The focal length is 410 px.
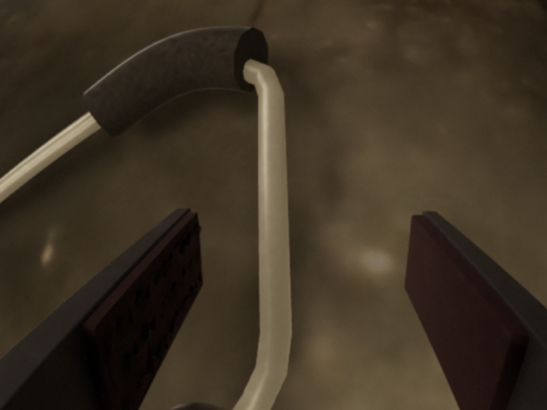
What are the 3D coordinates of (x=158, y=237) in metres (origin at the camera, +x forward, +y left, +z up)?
(0.078, 0.022, -0.006)

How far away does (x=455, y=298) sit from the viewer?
0.063 m

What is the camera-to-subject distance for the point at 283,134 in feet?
0.399

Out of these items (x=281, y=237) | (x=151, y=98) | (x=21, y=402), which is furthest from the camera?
(x=151, y=98)

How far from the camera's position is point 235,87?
0.440ft

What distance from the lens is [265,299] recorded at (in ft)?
0.334

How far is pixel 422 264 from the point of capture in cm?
8.4

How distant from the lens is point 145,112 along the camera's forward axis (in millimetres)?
148

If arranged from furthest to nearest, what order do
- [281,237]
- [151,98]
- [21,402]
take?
[151,98], [281,237], [21,402]

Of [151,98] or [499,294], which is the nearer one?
[499,294]

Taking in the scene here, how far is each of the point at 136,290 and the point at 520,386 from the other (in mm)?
56

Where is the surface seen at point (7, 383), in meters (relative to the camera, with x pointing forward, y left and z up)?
(0.033, 0.027, -0.018)

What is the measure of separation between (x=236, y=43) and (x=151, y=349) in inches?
3.82

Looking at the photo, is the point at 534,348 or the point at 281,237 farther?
the point at 281,237

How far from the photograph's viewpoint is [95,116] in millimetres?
139

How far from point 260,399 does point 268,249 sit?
3.8 centimetres

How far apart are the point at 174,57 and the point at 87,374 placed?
0.373ft

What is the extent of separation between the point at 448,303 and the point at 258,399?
0.174 feet

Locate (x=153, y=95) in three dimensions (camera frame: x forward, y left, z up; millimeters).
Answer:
(142, 43, 40)

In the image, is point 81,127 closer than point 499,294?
No

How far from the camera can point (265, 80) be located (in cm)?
12.7

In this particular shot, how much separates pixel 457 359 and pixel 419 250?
31 mm

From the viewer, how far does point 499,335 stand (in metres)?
0.045
